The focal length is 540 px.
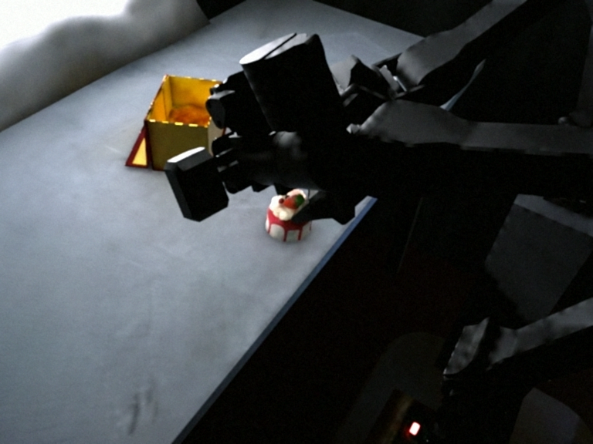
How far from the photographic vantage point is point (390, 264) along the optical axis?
1.719m

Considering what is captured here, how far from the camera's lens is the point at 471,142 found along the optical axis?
0.372 meters

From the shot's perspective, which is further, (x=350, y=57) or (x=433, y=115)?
(x=350, y=57)

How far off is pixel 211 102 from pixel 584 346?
0.364 meters

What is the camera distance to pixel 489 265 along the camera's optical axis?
3.307 feet

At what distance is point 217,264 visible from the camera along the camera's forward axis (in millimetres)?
761

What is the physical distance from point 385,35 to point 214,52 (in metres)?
0.416

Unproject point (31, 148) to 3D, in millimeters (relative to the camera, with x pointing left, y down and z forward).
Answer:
(442, -123, 907)

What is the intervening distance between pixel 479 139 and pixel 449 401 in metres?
0.265

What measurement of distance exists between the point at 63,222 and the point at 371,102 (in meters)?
0.540

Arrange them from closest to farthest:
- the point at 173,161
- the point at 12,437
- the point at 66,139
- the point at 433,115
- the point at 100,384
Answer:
the point at 433,115
the point at 173,161
the point at 12,437
the point at 100,384
the point at 66,139

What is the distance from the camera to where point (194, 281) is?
736 mm

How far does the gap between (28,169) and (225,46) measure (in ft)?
1.720

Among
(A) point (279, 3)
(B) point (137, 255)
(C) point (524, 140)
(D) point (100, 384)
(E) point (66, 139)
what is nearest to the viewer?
(C) point (524, 140)

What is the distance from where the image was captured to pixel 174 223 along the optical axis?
809 millimetres

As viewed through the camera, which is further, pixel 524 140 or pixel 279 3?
pixel 279 3

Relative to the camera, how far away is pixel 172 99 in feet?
3.111

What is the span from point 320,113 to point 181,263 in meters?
0.407

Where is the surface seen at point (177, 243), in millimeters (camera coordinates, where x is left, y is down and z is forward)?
(171, 31, 783)

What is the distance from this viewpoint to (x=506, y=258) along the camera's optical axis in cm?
97.7

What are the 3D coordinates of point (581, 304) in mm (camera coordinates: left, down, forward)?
(-229, 67, 436)

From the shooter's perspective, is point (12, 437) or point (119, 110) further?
point (119, 110)

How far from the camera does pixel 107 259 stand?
0.752 m
